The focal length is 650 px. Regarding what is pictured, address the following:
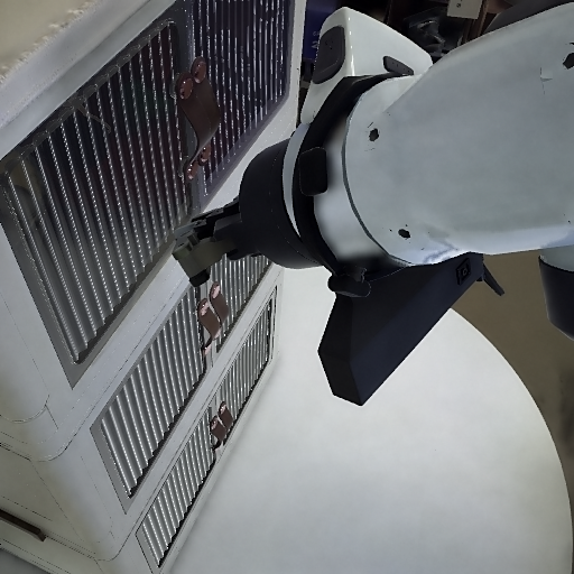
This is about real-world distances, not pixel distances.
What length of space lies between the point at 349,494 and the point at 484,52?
2.921ft

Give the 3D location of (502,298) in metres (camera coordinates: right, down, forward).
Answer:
(0.737, 0.040, 2.207)

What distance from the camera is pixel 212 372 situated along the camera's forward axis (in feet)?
2.606

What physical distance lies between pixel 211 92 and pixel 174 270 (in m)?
0.157

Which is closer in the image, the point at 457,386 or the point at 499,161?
the point at 499,161

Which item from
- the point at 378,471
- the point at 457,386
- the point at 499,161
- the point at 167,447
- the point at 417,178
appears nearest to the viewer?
the point at 499,161

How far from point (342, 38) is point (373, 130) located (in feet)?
0.232

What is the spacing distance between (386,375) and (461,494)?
76.2cm

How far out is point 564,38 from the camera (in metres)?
0.203

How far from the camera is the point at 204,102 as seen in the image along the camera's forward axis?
19.01 inches

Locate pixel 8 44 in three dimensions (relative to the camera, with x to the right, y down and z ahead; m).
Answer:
(-0.131, -0.114, 0.304)

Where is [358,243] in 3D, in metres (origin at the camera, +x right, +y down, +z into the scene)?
(0.032, -0.020, 0.294)

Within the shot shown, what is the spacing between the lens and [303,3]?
0.629 metres

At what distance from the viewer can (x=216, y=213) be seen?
1.347 ft

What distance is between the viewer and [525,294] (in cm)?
222.5

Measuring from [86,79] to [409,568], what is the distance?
2.803 ft

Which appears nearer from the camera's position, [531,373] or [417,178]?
[417,178]

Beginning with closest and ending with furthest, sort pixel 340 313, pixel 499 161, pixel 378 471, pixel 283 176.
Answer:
pixel 499 161, pixel 283 176, pixel 340 313, pixel 378 471

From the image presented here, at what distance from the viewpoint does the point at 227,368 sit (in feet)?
2.776

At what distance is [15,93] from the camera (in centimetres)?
29.8

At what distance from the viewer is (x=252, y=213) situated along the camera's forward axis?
349 mm

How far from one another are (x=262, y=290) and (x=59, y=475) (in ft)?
1.431
